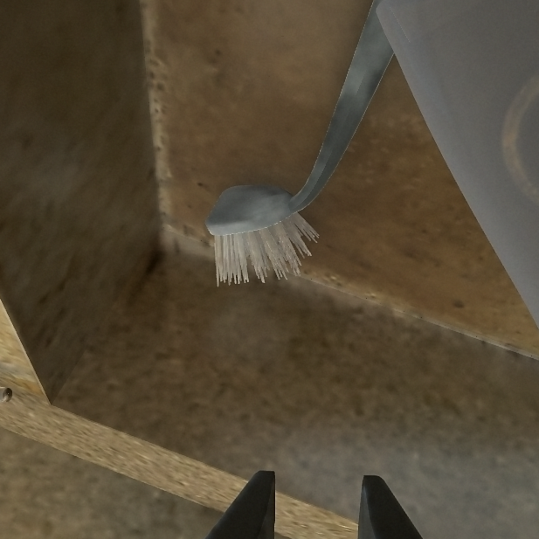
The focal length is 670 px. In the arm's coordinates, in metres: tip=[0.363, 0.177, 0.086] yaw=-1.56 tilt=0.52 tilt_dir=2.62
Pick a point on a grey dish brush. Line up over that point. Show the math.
Grey dish brush: pixel (253, 209)
Spot straight below the gripper: (483, 24)
Offset right in the picture ≈ -0.097 m
Offset up in the picture ≈ -0.143 m
Picture right, in the arm's axes = (cos(yaw), sin(yaw)) = (cos(-1.56), sin(-1.56)) = (0.011, -1.000)
Picture up, in the arm's axes = (-sin(yaw), cos(yaw)) = (1.000, 0.011)
Move = offset right * picture right + offset up * picture up = -0.097 * (0.011, -1.000) + (-0.143) * (1.000, 0.011) = (-0.144, 0.095) m
Target = tip + move = (0.363, 0.177) + (-0.144, 0.095) = (0.219, 0.272) m
Distance to move = sqrt((-0.144)^2 + 0.095^2) = 0.173 m
Already lined up (within 0.02 m)? 0.173 >= 0.02, so no
